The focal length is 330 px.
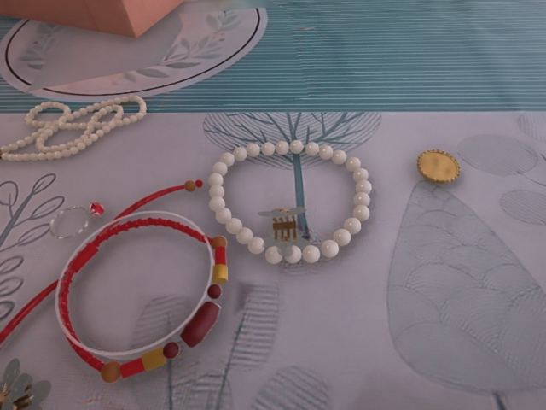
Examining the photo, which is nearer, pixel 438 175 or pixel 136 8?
pixel 438 175

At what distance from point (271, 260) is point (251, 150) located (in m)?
0.06

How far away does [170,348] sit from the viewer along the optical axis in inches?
4.13

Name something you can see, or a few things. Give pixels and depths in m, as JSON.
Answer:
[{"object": "ring", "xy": [90, 211], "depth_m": 0.148}, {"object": "gold round disc", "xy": [434, 170], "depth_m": 0.157}, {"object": "white pearl bracelet", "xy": [216, 183], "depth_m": 0.157}, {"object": "cream bead necklace", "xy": [112, 124], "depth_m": 0.190}, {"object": "red cord bracelet", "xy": [158, 355], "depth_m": 0.104}, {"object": "flower hair clip", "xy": [281, 243], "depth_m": 0.134}]

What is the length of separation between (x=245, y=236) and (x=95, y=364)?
6.8cm

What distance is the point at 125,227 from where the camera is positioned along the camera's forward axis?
5.53 inches

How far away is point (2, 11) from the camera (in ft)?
0.95

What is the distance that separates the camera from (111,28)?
258 mm

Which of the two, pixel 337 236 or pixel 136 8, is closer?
pixel 337 236

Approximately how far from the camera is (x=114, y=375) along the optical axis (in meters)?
0.10

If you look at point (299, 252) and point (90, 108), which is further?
point (90, 108)

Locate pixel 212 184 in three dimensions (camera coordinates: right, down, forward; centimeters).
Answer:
(-2.9, -1.0, 15.7)

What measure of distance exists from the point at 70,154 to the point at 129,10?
134mm

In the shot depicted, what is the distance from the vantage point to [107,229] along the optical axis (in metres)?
0.14

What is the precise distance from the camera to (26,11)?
0.28 metres

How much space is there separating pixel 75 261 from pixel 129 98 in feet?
0.39

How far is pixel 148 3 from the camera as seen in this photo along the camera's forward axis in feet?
0.85

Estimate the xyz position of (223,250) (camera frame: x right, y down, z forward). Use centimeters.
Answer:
(-2.0, 1.8, 12.9)
